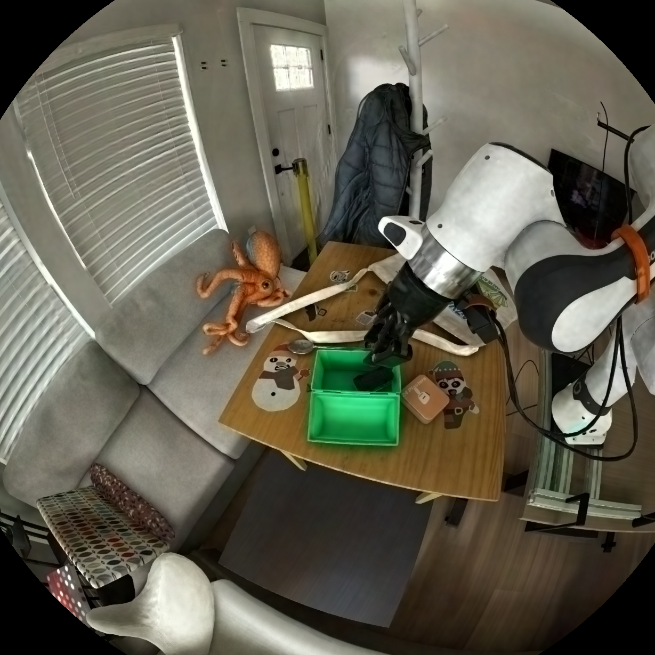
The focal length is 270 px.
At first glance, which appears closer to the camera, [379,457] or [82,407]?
[379,457]

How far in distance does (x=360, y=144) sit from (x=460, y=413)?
76.9 centimetres

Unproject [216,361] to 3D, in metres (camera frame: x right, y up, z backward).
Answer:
(-0.515, -0.157, -1.171)

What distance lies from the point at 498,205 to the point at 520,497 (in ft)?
4.96

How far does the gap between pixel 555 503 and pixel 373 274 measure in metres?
0.75

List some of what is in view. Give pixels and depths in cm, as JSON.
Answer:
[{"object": "speckled bolster cushion", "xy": [140, 516], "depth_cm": 65.4}, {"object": "white pillow", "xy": [184, 584], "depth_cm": 45.1}, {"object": "patterned cushion", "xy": [108, 526], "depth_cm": 53.7}, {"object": "orange plush octopus", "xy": [256, 289], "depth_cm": 128.4}, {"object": "white tote bag", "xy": [389, 273], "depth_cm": 63.8}, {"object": "coat stand", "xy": [412, 42], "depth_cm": 40.7}]

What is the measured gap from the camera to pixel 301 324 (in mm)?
576

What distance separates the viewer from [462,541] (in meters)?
0.87

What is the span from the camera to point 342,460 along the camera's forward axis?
38.2 centimetres

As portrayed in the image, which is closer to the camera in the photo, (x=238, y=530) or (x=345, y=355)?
(x=345, y=355)

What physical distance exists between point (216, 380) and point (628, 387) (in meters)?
1.26

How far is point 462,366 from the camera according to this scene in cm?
46.7

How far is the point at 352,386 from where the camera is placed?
1.515 ft

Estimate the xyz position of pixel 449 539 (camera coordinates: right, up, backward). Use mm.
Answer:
(564, -999, -897)

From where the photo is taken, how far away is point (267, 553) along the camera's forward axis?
0.65 metres

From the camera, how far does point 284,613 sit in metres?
0.58

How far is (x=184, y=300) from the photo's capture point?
3.883ft

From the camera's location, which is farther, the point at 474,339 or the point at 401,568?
the point at 401,568
